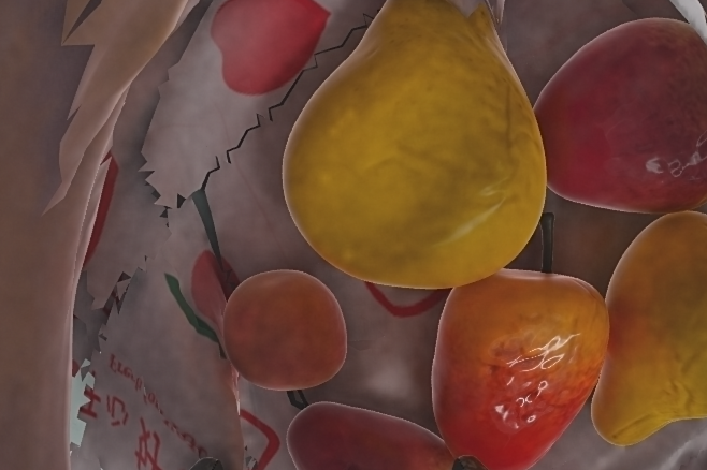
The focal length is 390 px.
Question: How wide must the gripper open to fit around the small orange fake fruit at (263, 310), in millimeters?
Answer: 39 millimeters

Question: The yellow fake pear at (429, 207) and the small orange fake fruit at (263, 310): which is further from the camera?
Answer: the small orange fake fruit

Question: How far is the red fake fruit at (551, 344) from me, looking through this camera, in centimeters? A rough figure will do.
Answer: 8 centimeters

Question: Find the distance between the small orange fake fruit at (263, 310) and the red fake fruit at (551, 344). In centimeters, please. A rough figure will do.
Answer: 7 centimeters

